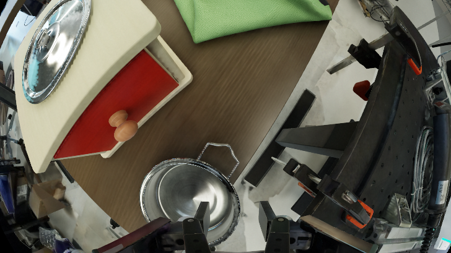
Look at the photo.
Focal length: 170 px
Query: How far is the point at <378, 152> displaced sideways from the gripper fingers, in centimetres? A rough figure will do. Write numbers in words.
Result: nineteen centimetres right
Query: Using the camera on the wrist, should the hand be nudged up or down to point right at the point at <209, 138>?
Result: up
Query: Measure the sideways offset of the point at <177, 210> from the jaws. [centimetres] A rough figure will do. Write numbers in words.
Result: six centimetres left
